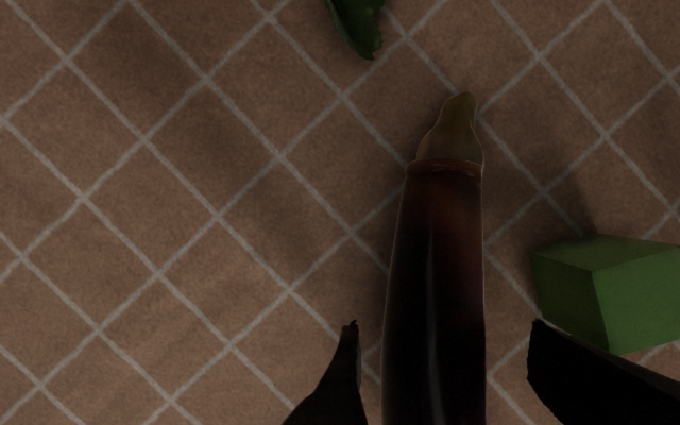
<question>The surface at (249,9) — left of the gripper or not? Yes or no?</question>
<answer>yes</answer>
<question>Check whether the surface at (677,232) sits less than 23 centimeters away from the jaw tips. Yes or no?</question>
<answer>yes</answer>
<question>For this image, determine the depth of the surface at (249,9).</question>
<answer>12.7 centimeters</answer>
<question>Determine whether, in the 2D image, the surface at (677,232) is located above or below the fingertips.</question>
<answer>above</answer>
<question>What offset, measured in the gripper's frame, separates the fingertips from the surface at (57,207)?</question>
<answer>left: 16.9 centimeters, up: 5.0 centimeters, forward: 3.0 centimeters</answer>
